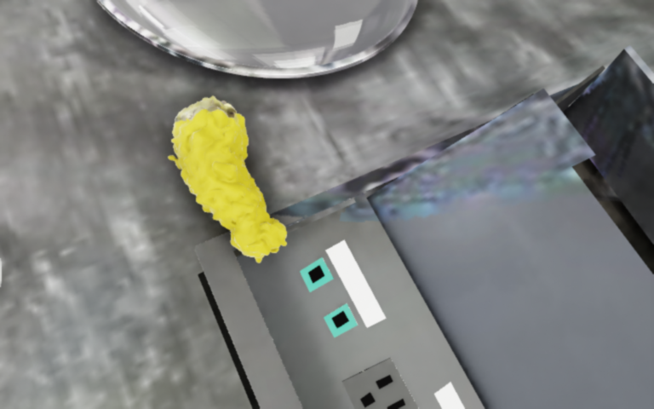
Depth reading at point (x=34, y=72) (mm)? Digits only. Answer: 175
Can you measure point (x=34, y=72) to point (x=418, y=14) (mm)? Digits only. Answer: 258
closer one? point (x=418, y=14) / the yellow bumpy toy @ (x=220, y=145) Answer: yellow bumpy toy @ (x=220, y=145)
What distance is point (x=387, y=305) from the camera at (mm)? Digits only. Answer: 174
